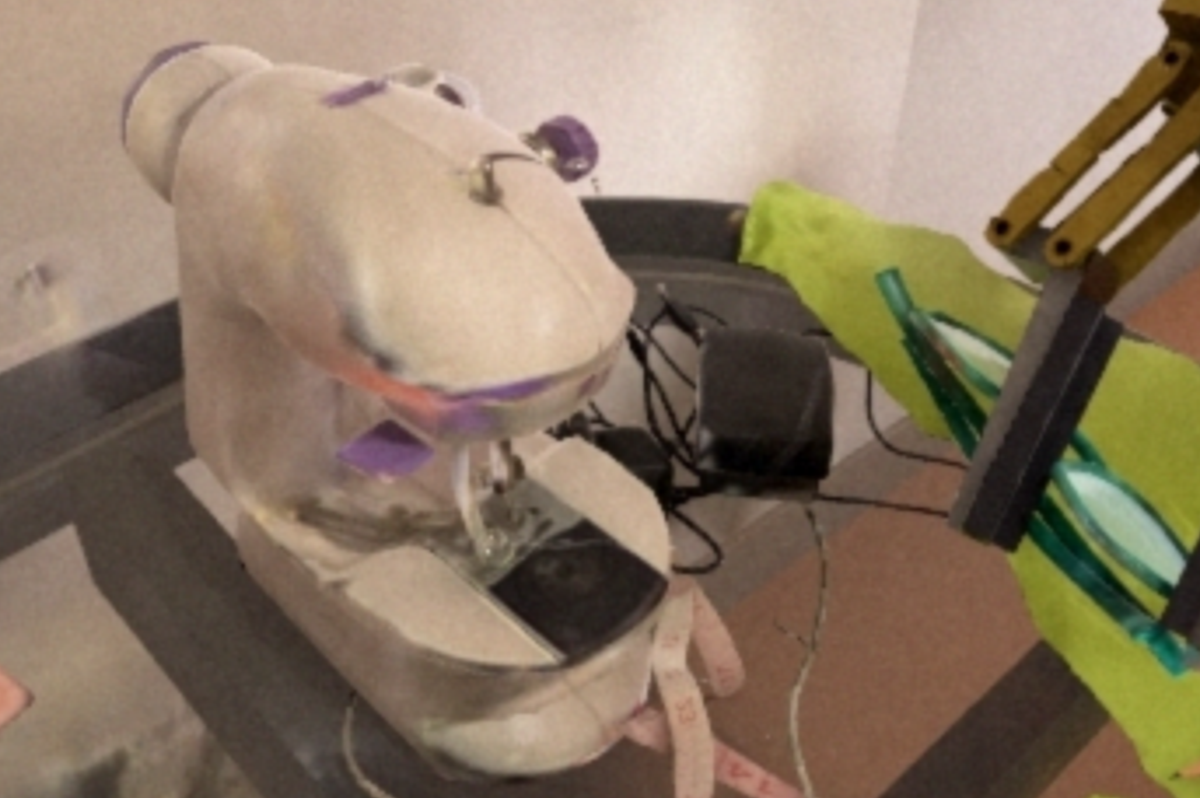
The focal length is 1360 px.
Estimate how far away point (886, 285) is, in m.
0.408
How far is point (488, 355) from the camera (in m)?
0.319
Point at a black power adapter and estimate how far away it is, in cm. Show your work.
Location: (774, 383)
Edge pixels: (696, 410), (831, 419)
Size in pixels = sqrt((831 - 696)**2 + (419 - 410)**2) = 135 px
Actual size ~ 5.0 cm
Distance from the camera = focal length * actual size / size in pixels = 1360 * 5.0 / 135 = 50.4 cm
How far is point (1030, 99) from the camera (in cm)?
135.3
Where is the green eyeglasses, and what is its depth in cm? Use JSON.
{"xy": [1100, 495], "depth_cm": 35.3}
